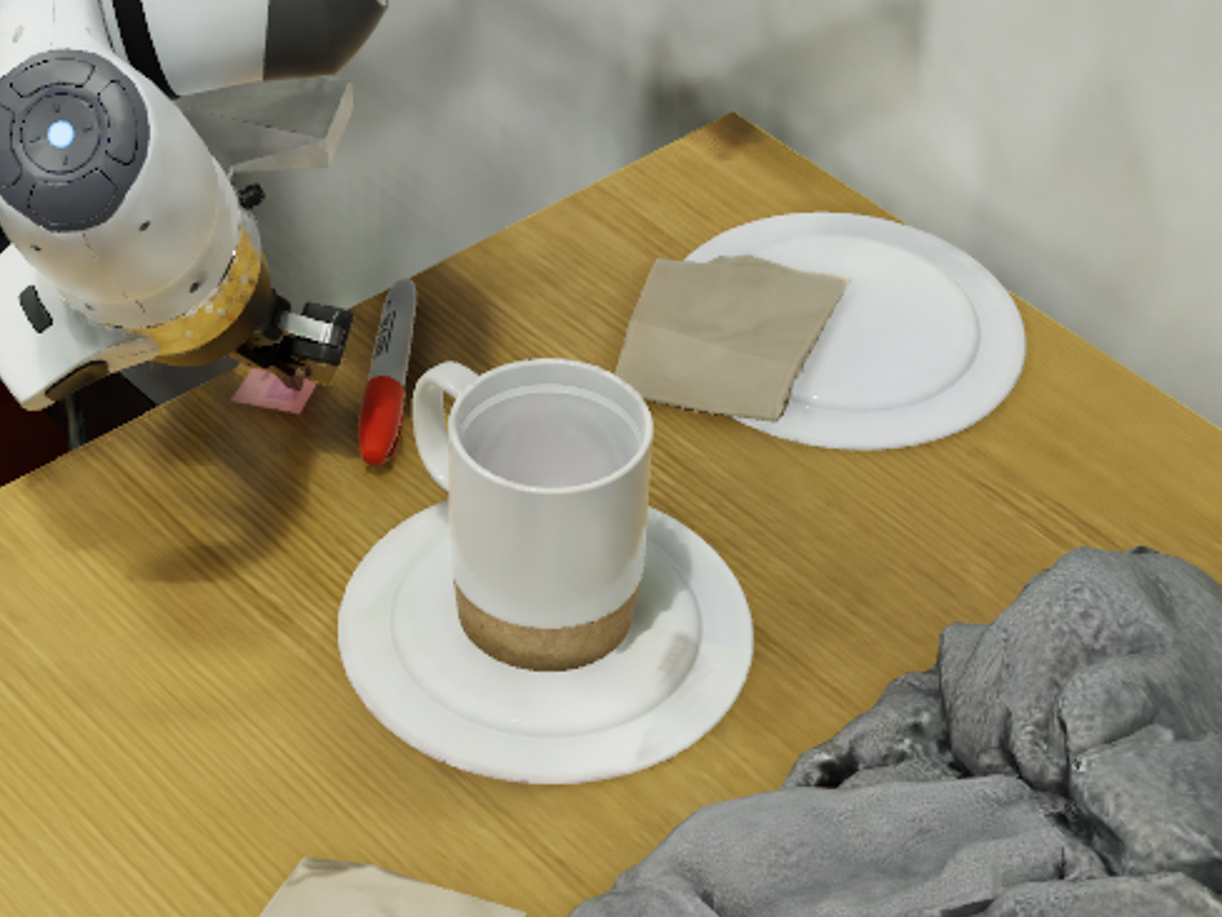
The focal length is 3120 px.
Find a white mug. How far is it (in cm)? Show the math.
Position in the image: (557, 509)
Opposite edges: (533, 358), (533, 670)
Apparent span = 670 - 358 = 312 px
Physical span: about 13.9 cm
Depth = focal length * physical span / apparent span = 3120 * 13.9 / 312 = 139.0 cm
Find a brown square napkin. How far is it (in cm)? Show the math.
Position in the image: (712, 334)
Opposite edges: (633, 315), (810, 352)
Apparent span = sqrt((810 - 633)^2 + (352 - 315)^2) = 181 px
Physical span: about 9.2 cm
Depth = focal length * physical span / apparent span = 3120 * 9.2 / 181 = 158.6 cm
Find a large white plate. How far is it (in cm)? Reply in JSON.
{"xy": [634, 715], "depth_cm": 137.6}
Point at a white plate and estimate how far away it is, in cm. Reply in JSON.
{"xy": [927, 336], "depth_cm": 158.5}
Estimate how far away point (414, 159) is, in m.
2.113
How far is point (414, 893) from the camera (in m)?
1.295
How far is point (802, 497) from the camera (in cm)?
150.2
